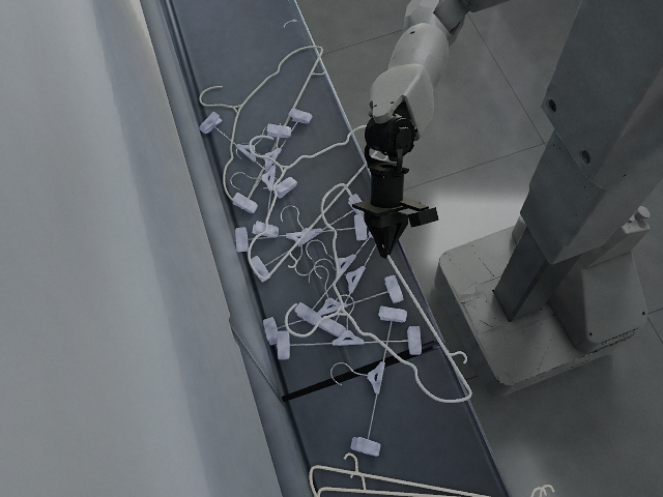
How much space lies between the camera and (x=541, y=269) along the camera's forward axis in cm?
166.0

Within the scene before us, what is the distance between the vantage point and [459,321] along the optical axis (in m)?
2.155

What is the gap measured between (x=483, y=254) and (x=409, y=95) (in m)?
1.215

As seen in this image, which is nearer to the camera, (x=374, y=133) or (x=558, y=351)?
(x=374, y=133)

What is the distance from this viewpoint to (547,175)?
54.84 inches

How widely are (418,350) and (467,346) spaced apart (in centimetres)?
107.2

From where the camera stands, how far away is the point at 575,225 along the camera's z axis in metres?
1.350

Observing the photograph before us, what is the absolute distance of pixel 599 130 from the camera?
1032mm

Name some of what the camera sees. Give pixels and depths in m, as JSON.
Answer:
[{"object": "clip hanger", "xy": [214, 120], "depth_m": 1.387}]

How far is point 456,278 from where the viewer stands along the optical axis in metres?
2.126

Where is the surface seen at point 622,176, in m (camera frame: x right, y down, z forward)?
(0.538, -0.133, 1.158)

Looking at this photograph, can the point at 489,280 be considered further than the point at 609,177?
Yes

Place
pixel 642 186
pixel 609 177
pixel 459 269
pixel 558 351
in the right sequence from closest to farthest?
pixel 609 177
pixel 642 186
pixel 558 351
pixel 459 269

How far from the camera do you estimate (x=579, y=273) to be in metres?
1.879

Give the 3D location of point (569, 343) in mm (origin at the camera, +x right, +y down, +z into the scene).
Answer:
(764, 305, 2009)

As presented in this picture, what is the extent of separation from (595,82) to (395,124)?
0.324 meters

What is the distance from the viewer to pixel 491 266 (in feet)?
7.000

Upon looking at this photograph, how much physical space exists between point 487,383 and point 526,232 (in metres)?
0.658
